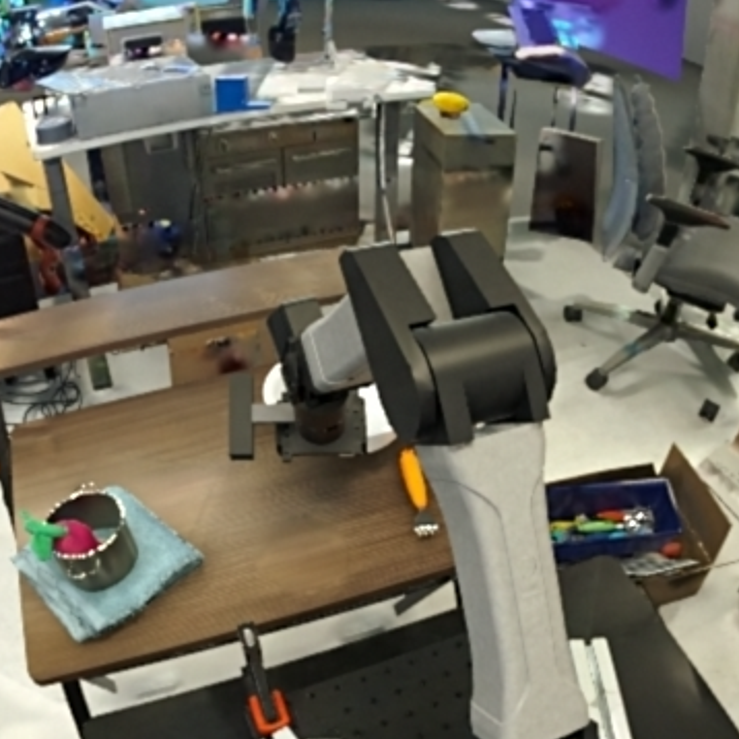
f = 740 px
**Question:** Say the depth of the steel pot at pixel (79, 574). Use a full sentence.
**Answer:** Along the camera's viewing axis, the steel pot at pixel (79, 574) is 72.2cm out.

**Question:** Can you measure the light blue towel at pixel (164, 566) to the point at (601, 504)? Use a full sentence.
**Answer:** The Euclidean distance from the light blue towel at pixel (164, 566) to the point at (601, 504) measures 112.1cm.

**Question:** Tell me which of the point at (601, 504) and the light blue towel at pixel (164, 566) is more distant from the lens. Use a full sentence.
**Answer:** Between the point at (601, 504) and the light blue towel at pixel (164, 566), the object deeper in the scene is the point at (601, 504).

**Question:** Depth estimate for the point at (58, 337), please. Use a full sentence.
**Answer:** From the viewpoint of this photo, the point at (58, 337) is 95.3cm away.

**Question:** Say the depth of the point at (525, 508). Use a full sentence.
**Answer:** The distance from the camera to the point at (525, 508) is 41.0cm.

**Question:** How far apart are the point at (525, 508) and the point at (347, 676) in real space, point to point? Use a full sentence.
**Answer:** The actual distance between the point at (525, 508) and the point at (347, 676) is close to 33.8cm.

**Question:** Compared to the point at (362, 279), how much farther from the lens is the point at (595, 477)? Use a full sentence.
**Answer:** Behind the point at (362, 279), at a greater camera distance, sits the point at (595, 477), by 115.4cm.

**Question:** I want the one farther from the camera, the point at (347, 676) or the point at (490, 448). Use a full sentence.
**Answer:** Depth comparison of the point at (347, 676) and the point at (490, 448): the farther is the point at (347, 676).

